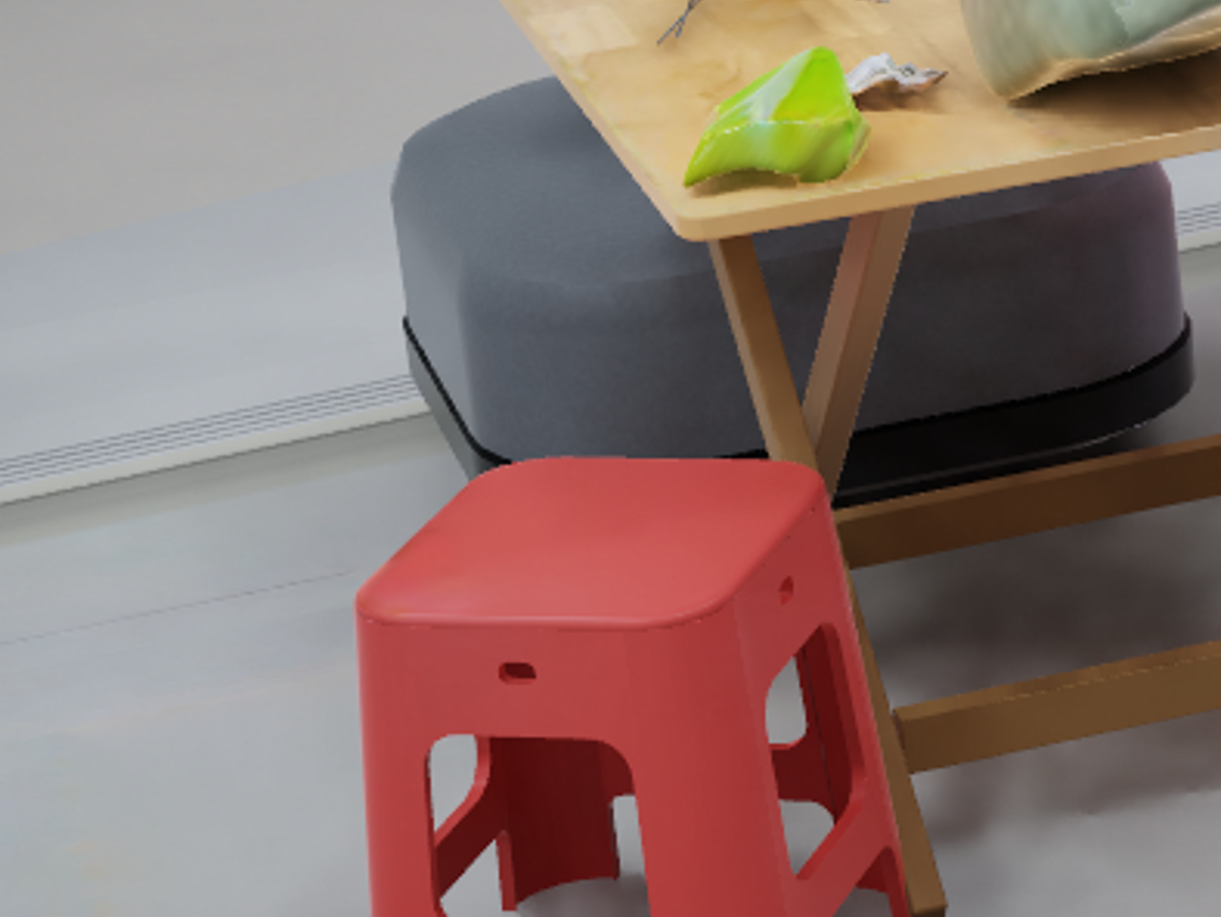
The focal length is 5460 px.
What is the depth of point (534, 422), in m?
4.19
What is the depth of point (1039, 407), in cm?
424.7
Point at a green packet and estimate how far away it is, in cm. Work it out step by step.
Pixel: (804, 140)
Edge pixels: (681, 185), (851, 100)
Size in pixels = sqrt((851 - 681)**2 + (185 - 100)**2) = 190 px
Real size ~ 11.7 cm
Depth = focal length * real size / size in pixels = 5460 * 11.7 / 190 = 336.2 cm
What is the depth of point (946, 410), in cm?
422.8
